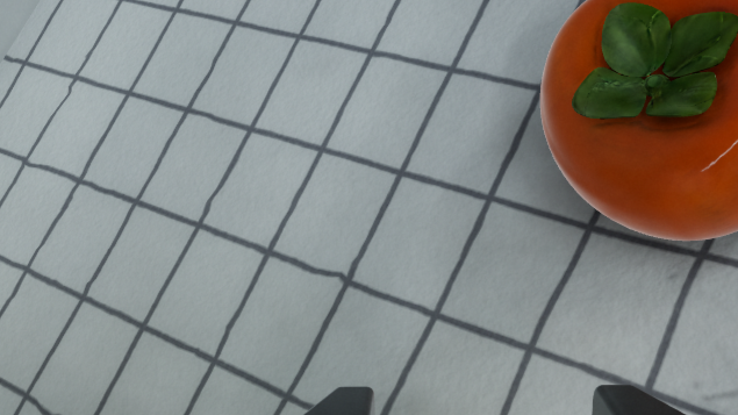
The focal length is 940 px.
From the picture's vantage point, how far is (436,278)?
1.110ft

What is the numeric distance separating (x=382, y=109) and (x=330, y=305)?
8.3 cm

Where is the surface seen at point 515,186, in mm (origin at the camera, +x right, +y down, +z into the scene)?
(53, -8, 340)

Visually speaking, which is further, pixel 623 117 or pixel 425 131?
pixel 425 131

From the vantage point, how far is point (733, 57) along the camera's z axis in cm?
26.6

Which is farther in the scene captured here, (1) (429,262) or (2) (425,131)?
(2) (425,131)

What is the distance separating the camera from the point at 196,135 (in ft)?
1.370

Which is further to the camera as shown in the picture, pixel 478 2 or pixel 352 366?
pixel 478 2

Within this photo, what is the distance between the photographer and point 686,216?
264 mm

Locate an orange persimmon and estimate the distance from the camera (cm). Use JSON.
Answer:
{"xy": [732, 95], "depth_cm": 25.8}

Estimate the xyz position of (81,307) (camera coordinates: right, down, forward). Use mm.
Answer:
(-123, 43, 403)

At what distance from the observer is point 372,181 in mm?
367

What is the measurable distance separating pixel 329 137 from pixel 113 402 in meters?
0.137

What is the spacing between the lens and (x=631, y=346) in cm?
29.6

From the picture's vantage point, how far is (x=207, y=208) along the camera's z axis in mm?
397

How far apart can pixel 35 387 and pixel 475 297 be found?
0.194 meters

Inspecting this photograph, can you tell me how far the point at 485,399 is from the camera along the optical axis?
30.9 centimetres

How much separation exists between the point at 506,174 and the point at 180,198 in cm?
14.5
